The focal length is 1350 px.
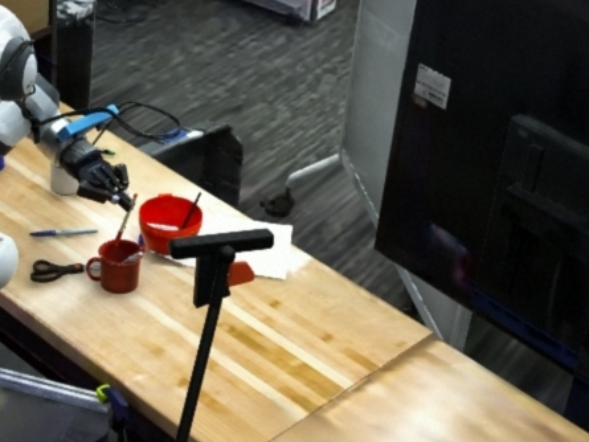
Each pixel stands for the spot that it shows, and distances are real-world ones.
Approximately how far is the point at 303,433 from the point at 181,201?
68.4 centimetres

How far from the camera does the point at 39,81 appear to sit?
8.601ft

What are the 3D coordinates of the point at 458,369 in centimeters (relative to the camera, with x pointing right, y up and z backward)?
(32.7, -29.6, -268.9)

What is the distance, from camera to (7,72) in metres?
2.21

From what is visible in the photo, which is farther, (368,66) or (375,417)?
(368,66)

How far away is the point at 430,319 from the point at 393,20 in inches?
37.16

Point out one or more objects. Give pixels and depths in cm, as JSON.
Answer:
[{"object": "black scissors", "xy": [74, 269], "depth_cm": 279.7}, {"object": "dark red mug", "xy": [125, 273], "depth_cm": 273.7}]

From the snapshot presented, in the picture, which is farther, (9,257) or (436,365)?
(436,365)

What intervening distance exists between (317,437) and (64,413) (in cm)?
47.1

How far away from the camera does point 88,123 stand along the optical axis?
2.64m

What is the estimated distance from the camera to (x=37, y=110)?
8.598ft

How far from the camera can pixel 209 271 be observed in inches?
85.67

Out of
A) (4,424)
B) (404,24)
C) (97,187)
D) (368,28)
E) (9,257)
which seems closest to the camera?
(9,257)

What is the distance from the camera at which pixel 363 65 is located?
4514 millimetres

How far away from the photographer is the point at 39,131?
2.65 metres

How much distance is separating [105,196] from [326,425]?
2.031 feet

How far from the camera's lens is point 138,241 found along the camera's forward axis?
2911 millimetres

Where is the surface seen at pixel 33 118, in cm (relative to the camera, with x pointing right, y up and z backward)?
(-50.0, 19.7, -260.7)
